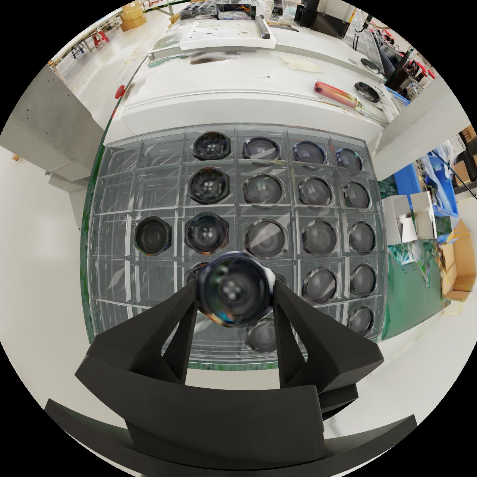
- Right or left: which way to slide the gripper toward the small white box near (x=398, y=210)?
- Right, judging by the image.
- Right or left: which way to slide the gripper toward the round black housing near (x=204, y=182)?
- Left, judging by the image.
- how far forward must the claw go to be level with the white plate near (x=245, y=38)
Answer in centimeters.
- 18.8 centimeters.
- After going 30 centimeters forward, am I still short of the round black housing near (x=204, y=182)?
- Nope.
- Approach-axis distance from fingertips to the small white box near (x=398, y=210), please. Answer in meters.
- Close to 0.213 meters.
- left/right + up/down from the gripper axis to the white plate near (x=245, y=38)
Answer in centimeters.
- Move 1.0 centimeters right and 28.4 centimeters up.
